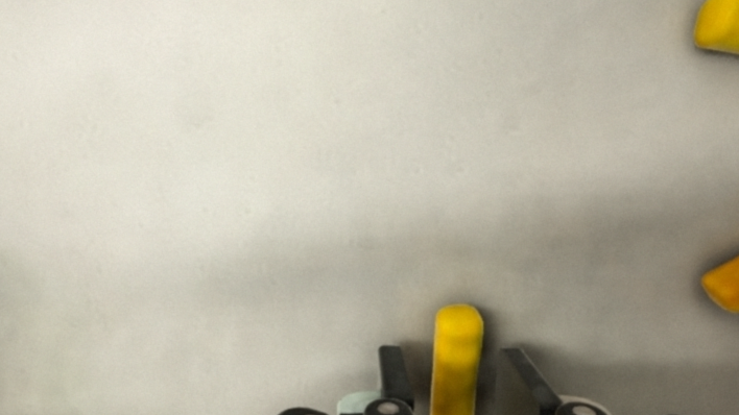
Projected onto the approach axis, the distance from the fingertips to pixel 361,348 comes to 0.8 cm.
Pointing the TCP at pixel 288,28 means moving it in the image up.
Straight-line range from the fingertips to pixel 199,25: 13.0 cm.
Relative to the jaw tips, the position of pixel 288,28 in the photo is higher.
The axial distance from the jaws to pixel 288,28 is 0.8 cm.
